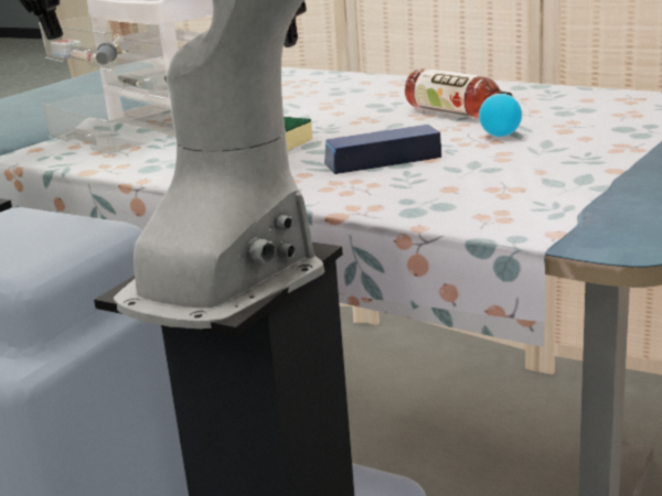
### Estimate the real-world distance between the blue box at [428, 144] and the blue ball at [497, 122].
Roughly 0.12 m

### Estimate the real-world distance between the point at [590, 54] and the point at [600, 335].
Roughly 0.67 m

### Estimate the real-world distance between the point at [407, 158] and the point at [52, 7].
Roughly 0.58 m

### Estimate the real-world distance between the point at [660, 61] and the point at [431, 12].
Roughly 0.49 m

### What depth does the camera see the blue ball at [497, 122] at?
Roughly 1.35 m

### Please report the distance between the lens and the blue box at [428, 144].
Roughly 1.30 m

### Estimate how far from the lens the point at [458, 64] is.
Roughly 2.00 m

